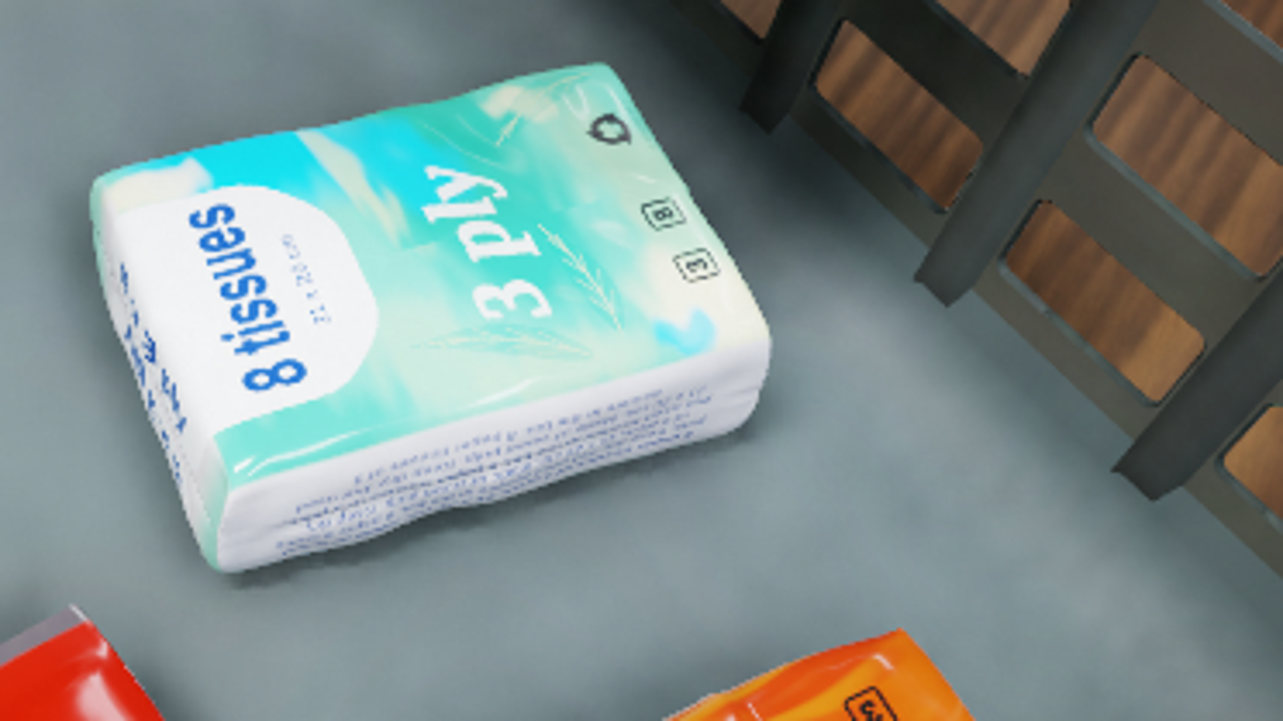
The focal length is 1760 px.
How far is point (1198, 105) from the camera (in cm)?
31.5
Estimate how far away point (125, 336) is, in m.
0.227
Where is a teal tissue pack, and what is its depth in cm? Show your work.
Pixel: (329, 270)
Opposite edges: (138, 385), (702, 218)
Size in pixels = √((702 − 138)² + (385 − 218)²) = 588 px
Physical size ≈ 7.3 cm
Distance = focal length × physical size / size in pixels = 1760 × 7.3 / 588 = 21.9 cm
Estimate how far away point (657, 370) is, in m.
0.210
